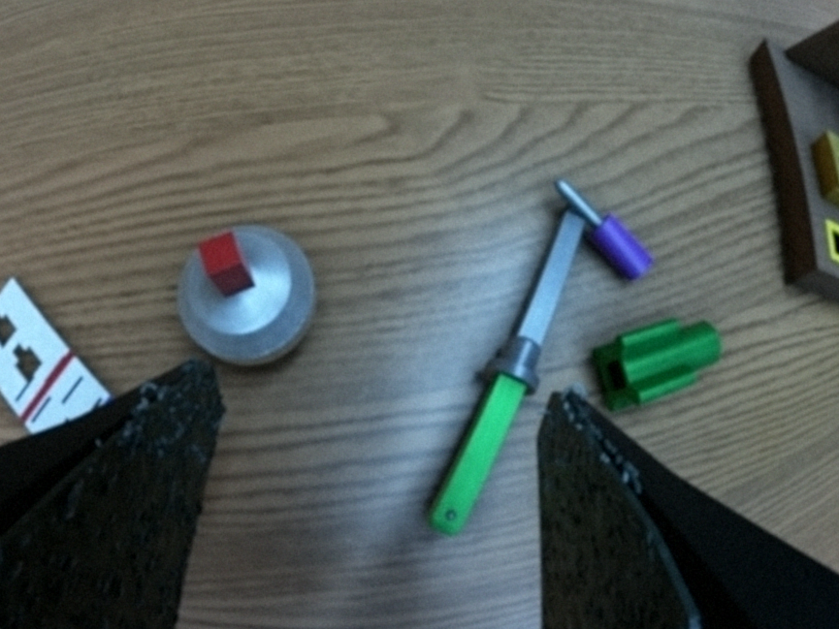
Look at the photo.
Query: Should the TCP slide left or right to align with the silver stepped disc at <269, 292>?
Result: left
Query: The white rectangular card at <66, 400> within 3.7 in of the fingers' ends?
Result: nope
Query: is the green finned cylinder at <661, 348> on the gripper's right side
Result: yep
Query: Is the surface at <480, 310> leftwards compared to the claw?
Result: nope
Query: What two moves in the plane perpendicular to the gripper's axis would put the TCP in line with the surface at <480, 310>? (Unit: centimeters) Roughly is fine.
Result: 3 cm right / 4 cm down
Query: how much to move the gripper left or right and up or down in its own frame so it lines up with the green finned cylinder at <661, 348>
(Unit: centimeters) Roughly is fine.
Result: 9 cm right / 3 cm down
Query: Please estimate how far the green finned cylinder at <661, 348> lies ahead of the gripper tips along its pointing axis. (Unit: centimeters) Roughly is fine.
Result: 6 cm
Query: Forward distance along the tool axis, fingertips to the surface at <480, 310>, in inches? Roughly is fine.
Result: 3 in
